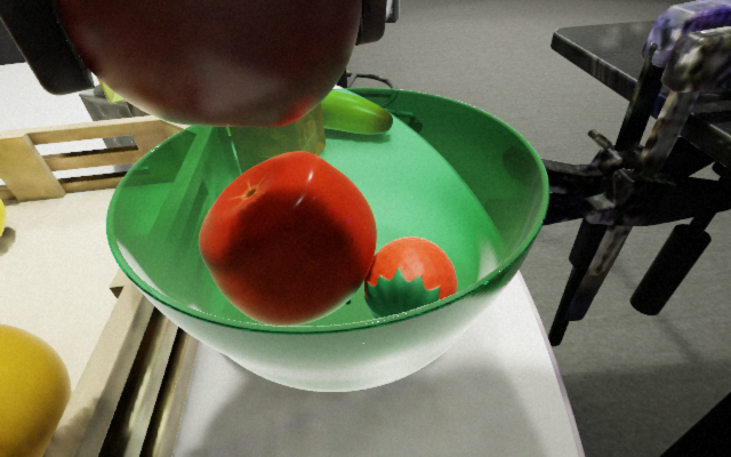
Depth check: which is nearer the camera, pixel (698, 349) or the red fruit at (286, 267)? The red fruit at (286, 267).
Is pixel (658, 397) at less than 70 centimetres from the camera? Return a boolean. False
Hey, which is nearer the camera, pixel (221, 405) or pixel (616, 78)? Pixel (221, 405).
